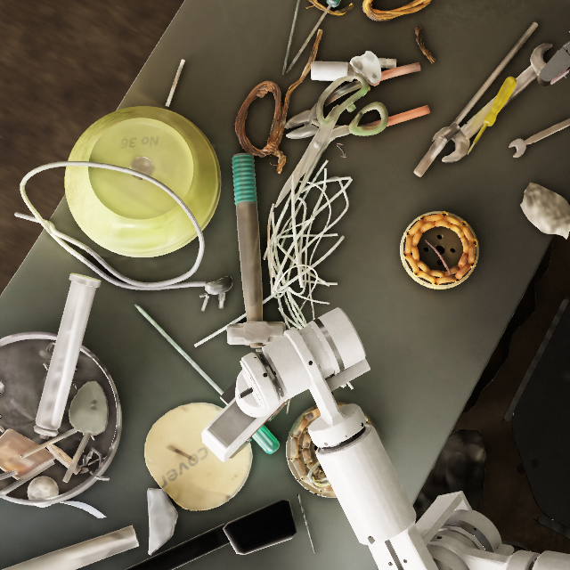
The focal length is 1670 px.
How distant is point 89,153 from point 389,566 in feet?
2.462

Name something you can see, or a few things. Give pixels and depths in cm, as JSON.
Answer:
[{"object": "green handled scissors", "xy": [319, 145], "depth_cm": 241.5}, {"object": "flat brown block", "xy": [11, 439], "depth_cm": 227.1}, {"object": "large green screwdriver", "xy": [198, 368], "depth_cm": 235.3}]

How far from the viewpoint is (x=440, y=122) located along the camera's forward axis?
2.448 meters

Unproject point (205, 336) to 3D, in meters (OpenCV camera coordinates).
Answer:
(-0.113, 0.073, 2.373)

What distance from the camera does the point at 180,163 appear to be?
2319 millimetres

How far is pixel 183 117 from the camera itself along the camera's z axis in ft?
7.881

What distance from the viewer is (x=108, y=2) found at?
3261 mm

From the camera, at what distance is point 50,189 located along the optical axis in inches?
125.37

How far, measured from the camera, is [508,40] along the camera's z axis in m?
2.477

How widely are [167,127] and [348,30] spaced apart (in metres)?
0.332

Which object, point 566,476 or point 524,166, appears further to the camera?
point 566,476

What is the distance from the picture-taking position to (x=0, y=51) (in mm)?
3233

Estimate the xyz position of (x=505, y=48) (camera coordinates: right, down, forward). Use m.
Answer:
(0.326, -0.349, 2.474)

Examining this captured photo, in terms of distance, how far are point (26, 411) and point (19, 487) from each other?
4.09 inches

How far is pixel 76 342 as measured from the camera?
226.1cm

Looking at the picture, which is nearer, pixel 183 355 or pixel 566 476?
pixel 183 355

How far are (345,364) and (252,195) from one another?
0.571m

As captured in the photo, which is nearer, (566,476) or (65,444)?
(65,444)
